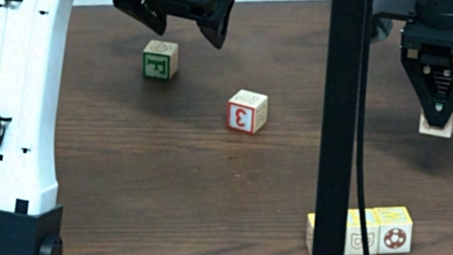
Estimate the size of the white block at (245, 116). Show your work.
Actual size ≈ 4.1 cm
Edges: (242, 131), (251, 92)
Size in pixels = √((251 - 242)² + (131 - 92)²) = 40 px
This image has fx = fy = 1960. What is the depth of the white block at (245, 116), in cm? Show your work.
Depth = focal length · actual size / size in pixels = 1960 · 4.1 / 40 = 200.9 cm
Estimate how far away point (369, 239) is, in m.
1.732
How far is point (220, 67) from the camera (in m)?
2.074
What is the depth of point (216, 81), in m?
2.041
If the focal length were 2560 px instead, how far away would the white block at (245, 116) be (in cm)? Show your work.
Depth = focal length · actual size / size in pixels = 2560 · 4.1 / 40 = 262.4 cm
